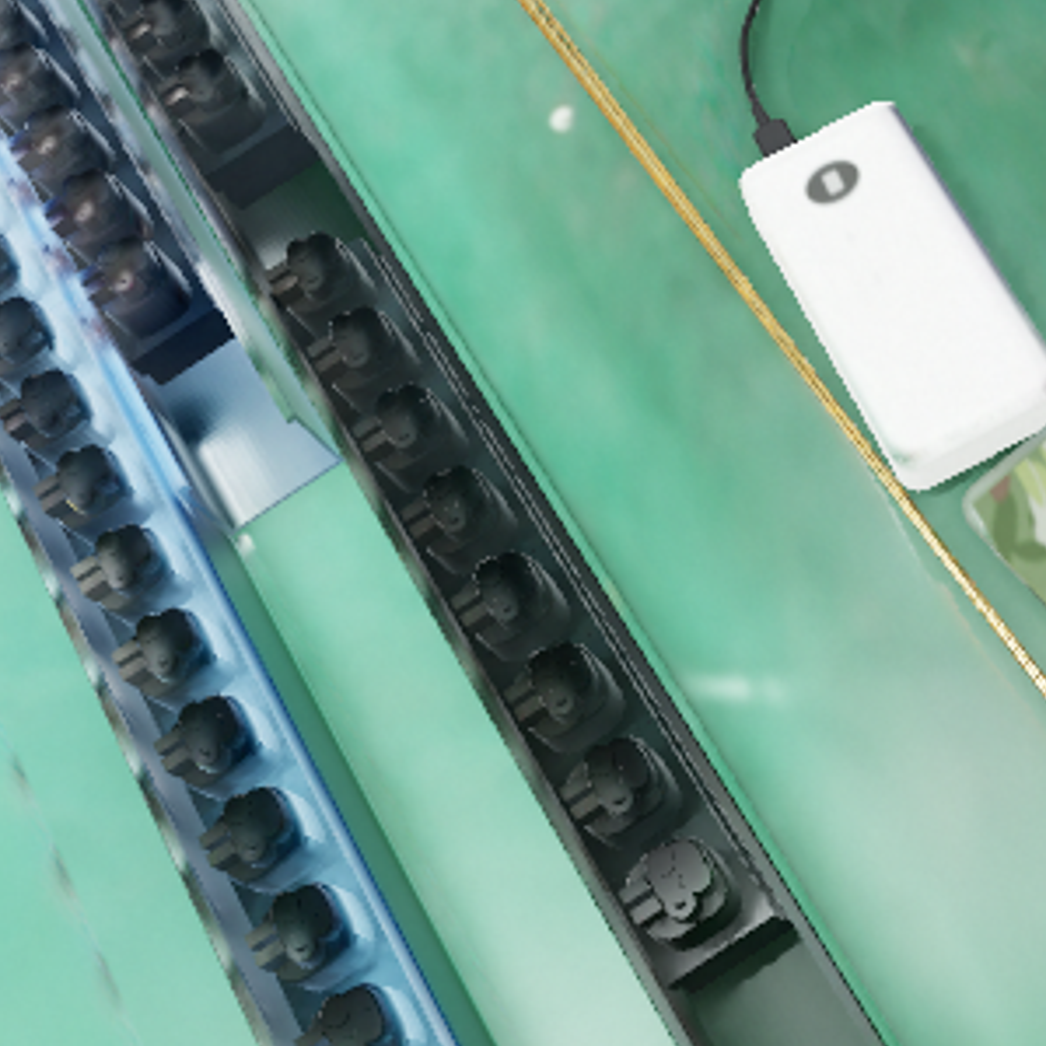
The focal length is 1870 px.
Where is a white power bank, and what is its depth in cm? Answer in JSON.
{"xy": [841, 190], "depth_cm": 75.5}
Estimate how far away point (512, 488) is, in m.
0.729
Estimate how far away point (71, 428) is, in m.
0.764
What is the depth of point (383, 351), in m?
0.735
